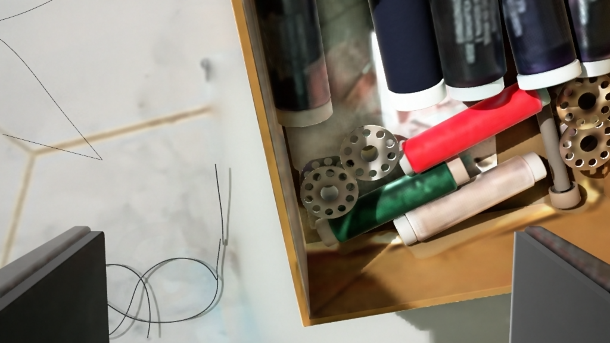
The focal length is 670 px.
The range from the camera to the navy thread spool at (545, 52) is 205 millimetres.
Measured from the camera, pixel (317, 59) is 213 millimetres away.
Seen from the camera, the beige thread spool at (433, 223) lies at a depth of 238 millimetres.
Along the camera's viewing axis, the dark blue thread spool at (414, 84) is 214 millimetres out.
Seen from the camera, the metal bobbin at (364, 163) lies at a depth of 232 millimetres.
The distance from the camera to the red thread spool at (465, 123) comes out to 228 millimetres.
In this image, the depth of pixel (359, 152) is roughly 231 millimetres.
From where the picture was taken, pixel (349, 228) is about 241 millimetres away.
